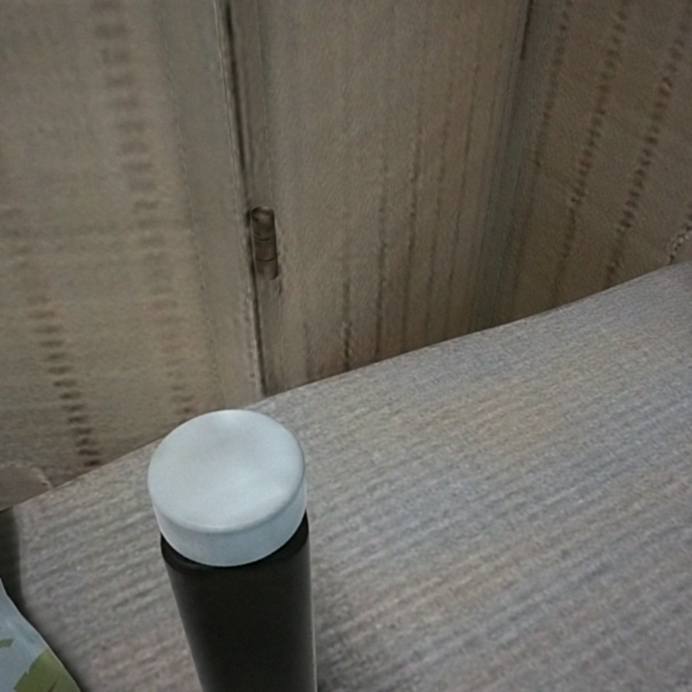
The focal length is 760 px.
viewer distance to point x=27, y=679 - 287 millimetres.
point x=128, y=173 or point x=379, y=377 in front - Point x=128, y=173.
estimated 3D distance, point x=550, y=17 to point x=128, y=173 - 529 millimetres.
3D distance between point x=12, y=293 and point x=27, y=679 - 208 millimetres.
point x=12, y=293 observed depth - 411 millimetres.
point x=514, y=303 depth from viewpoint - 941 millimetres.
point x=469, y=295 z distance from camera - 937 millimetres.
